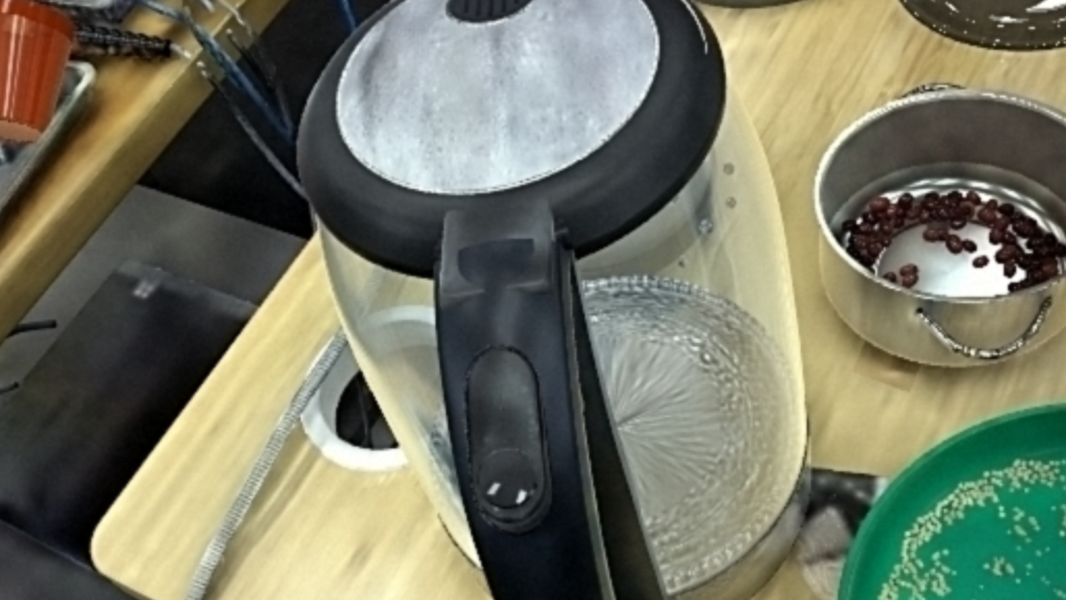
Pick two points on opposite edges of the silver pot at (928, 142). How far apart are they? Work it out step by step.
Actual span ~ 12.7 cm
Edge pixels: (898, 357), (1011, 93)
Span in pixels = sqrt((1011 - 898)**2 + (357 - 93)**2) = 287 px
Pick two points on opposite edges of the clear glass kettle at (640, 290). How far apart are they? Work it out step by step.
Actual span ~ 13.4 cm
Edge pixels: (377, 401), (783, 231)
Span in pixels = sqrt((783 - 377)**2 + (401 - 231)**2) = 440 px
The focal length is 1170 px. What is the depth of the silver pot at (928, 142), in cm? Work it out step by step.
Depth = focal length * actual span / span in pixels = 1170 * 12.7 / 287 = 51.8 cm
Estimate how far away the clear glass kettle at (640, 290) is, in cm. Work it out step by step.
Depth = focal length * actual span / span in pixels = 1170 * 13.4 / 440 = 35.6 cm
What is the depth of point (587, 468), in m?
0.28
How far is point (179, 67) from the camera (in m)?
0.86
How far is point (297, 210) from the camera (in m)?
1.78
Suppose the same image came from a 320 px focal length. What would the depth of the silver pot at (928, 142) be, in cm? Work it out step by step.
Depth = focal length * actual span / span in pixels = 320 * 12.7 / 287 = 14.2 cm
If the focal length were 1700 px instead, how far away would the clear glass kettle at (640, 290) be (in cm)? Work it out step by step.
Depth = focal length * actual span / span in pixels = 1700 * 13.4 / 440 = 51.8 cm
